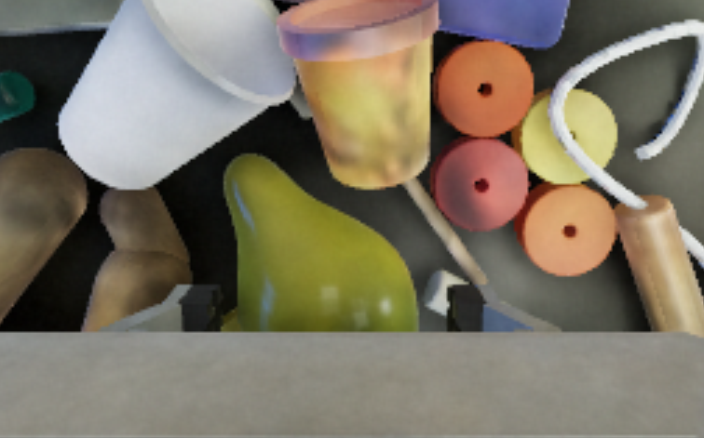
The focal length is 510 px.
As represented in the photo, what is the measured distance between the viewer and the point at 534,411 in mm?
108

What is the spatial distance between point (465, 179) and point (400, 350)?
8.6 cm

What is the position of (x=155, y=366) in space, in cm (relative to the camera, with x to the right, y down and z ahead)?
(-4.3, 3.1, 12.1)

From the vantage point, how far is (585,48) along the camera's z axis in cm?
18.8

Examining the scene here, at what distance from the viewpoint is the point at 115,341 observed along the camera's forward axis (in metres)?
0.131

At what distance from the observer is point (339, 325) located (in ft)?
0.517

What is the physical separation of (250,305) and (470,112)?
3.99 inches

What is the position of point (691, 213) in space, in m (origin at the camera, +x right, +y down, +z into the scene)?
(0.137, -0.005, 0.209)

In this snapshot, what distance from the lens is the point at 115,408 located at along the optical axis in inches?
4.28

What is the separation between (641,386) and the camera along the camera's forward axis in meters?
0.115

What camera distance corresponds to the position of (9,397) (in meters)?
0.112

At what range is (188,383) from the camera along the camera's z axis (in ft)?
0.380

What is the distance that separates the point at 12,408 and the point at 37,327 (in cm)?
13.3

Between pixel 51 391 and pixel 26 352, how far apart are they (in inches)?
0.76
